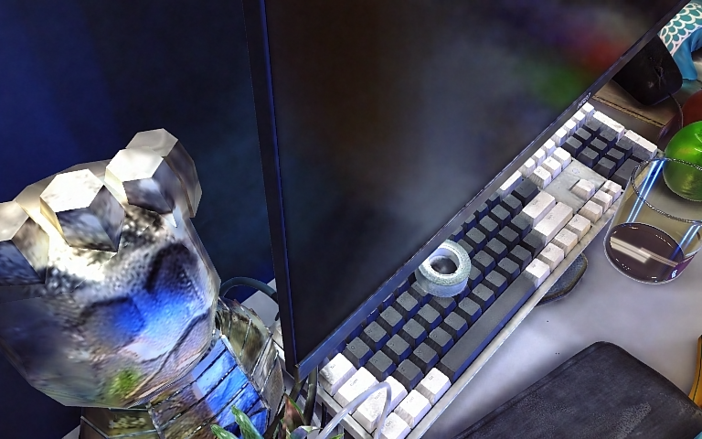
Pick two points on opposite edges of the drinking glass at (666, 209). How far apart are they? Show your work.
True size: about 11.5 cm
Endpoints: (636, 280), (687, 161)
Size in the image = sqrt((687 - 636)^2 + (280 - 161)^2) = 129 px
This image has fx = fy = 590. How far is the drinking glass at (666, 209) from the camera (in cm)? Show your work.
Distance from the camera = focal length * true size / size in the image = 590 * 11.5 / 129 = 52.6 cm
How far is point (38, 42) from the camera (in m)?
0.280
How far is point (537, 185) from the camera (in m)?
0.572
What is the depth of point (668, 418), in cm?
42.7
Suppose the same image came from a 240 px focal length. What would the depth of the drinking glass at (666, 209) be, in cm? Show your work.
Distance from the camera = focal length * true size / size in the image = 240 * 11.5 / 129 = 21.4 cm
